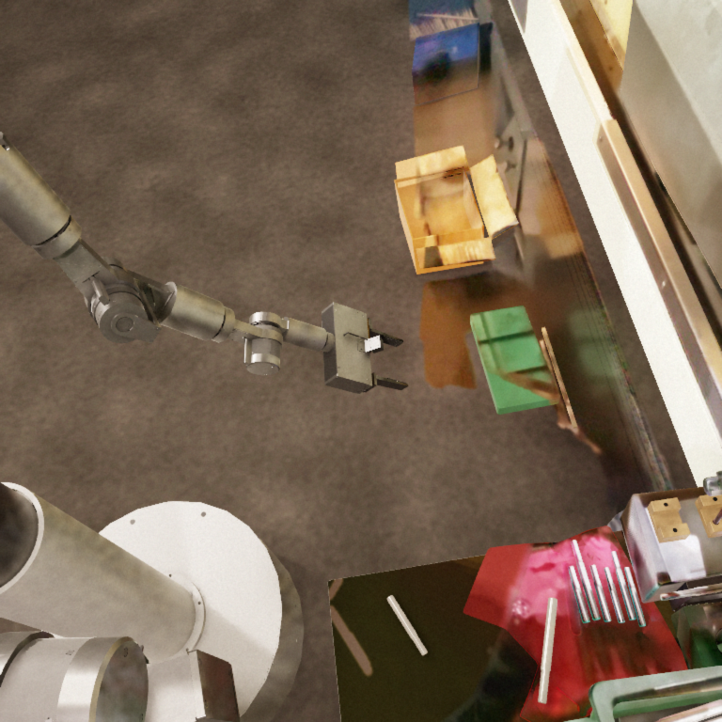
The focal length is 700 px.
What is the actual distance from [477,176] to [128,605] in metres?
1.506

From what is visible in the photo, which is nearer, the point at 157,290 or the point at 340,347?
the point at 157,290

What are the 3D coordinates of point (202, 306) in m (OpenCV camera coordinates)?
(-0.257, -0.089, 1.127)

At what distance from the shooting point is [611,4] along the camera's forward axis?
1.294m

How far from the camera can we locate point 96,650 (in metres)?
0.324

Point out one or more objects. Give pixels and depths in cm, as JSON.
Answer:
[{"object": "rod", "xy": [550, 610], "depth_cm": 88.3}, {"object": "pink red cloth", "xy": [511, 572], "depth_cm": 92.5}, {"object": "tan block", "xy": [669, 529], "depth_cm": 81.4}, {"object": "green block", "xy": [509, 366], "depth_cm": 167.5}, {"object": "cardboard box", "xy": [452, 213], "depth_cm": 219.8}]

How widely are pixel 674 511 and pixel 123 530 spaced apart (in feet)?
3.771

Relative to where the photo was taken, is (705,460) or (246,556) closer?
(705,460)

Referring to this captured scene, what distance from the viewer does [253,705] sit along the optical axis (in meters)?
1.337

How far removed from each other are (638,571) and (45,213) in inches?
34.24

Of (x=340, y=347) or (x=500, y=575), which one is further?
(x=340, y=347)

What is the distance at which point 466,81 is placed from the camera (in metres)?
2.432

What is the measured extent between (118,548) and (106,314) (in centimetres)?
42.9

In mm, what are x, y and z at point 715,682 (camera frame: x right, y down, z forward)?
(364, 329, 714)

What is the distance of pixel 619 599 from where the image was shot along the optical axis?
0.892 meters

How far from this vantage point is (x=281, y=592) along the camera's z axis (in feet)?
4.691

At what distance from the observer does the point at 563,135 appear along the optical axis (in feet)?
4.547

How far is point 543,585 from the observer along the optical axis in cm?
90.9
